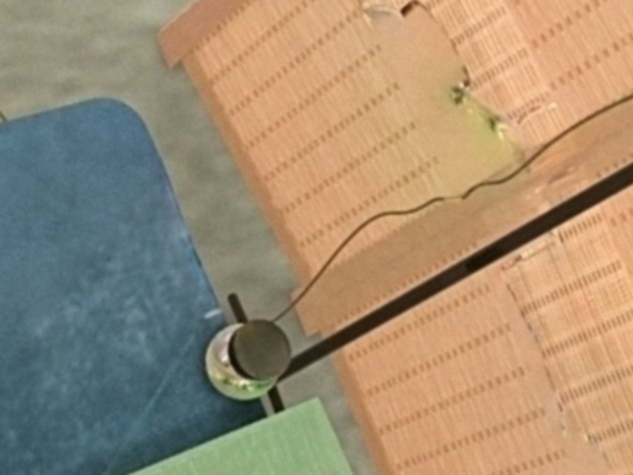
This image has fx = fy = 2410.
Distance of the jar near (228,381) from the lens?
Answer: Its depth is about 2.6 m.
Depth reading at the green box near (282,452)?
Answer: Roughly 2.5 m.
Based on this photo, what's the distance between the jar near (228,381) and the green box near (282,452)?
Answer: I'd say 0.1 m.
